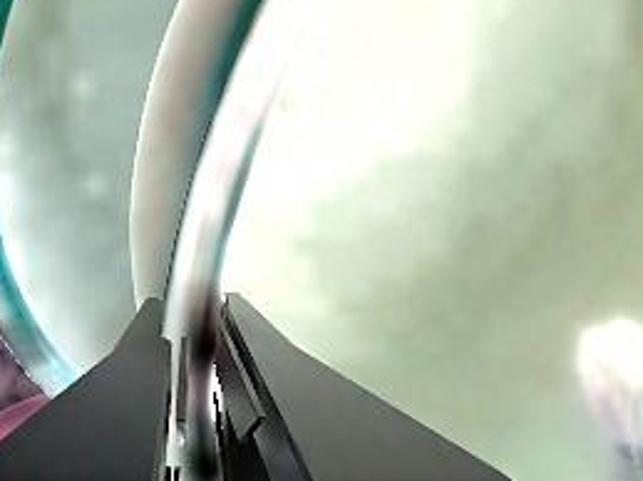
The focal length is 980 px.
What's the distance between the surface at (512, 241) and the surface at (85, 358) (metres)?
It comes to 0.134 metres.
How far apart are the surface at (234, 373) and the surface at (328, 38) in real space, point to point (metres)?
Around 0.122 metres, point to point.
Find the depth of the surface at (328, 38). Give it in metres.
About 0.231 metres from the camera.
